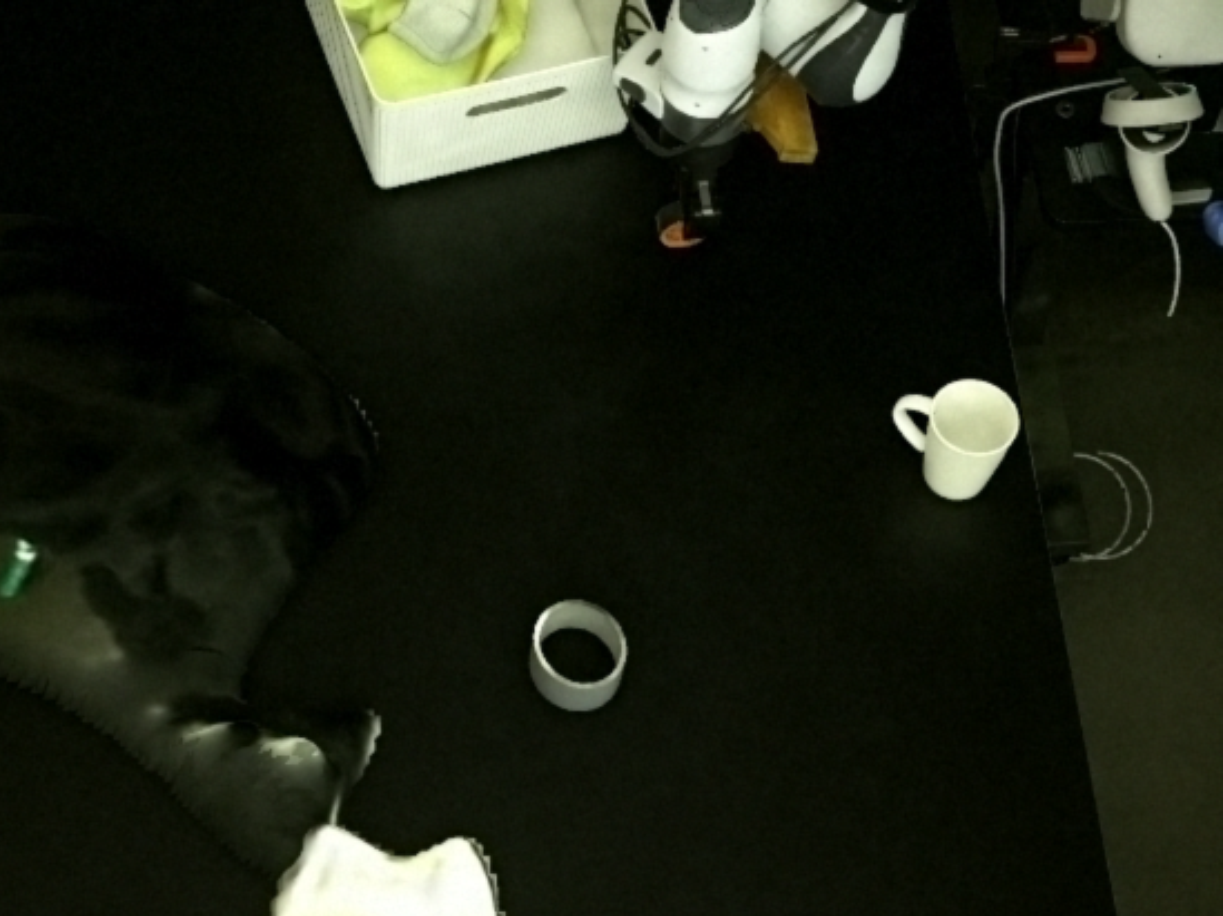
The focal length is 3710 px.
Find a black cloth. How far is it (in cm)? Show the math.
Pixel: (70, 531)
Endpoints: (4, 680), (256, 318)
Span in pixels = √((256 − 4)² + (680 − 318)²) = 441 px
True span ≈ 43.7 cm
Depth = focal length × true span / span in pixels = 3710 × 43.7 / 441 = 367.6 cm
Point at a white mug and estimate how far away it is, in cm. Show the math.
Pixel: (967, 458)
Endpoints: (924, 453), (1015, 406)
Span in pixels = √((1015 − 924)² + (453 − 406)²) = 102 px
True span ≈ 9.7 cm
Depth = focal length × true span / span in pixels = 3710 × 9.7 / 102 = 352.8 cm
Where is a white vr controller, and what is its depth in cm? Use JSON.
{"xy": [1137, 125], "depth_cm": 352.5}
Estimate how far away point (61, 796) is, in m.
3.360
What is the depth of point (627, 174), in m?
3.702
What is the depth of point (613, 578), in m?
3.481
